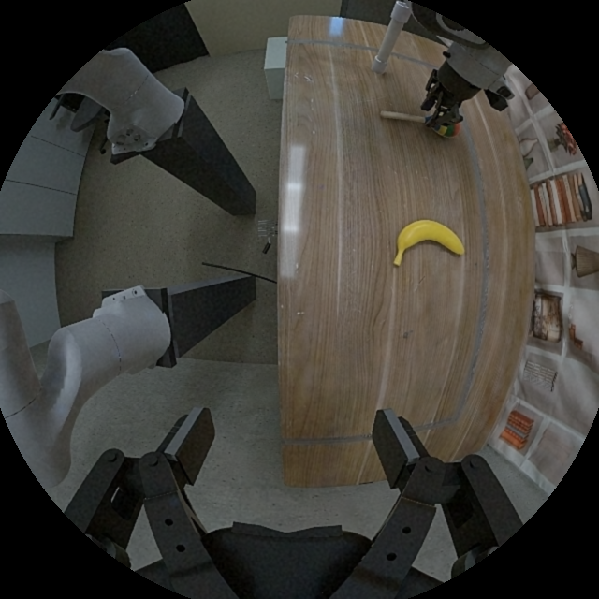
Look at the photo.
For the surface at (250, 316) and the white pipe near (380, 65), which is farther from the camera? Answer in JSON.
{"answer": "surface at (250, 316)"}
What depth would a depth sensor at the camera report for the yellow toy banana near (418, 235) in meters? Answer in JSON.
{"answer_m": 0.341}
Camera-to-surface at (153, 171) range in meters? Answer in JSON.
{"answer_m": 1.147}
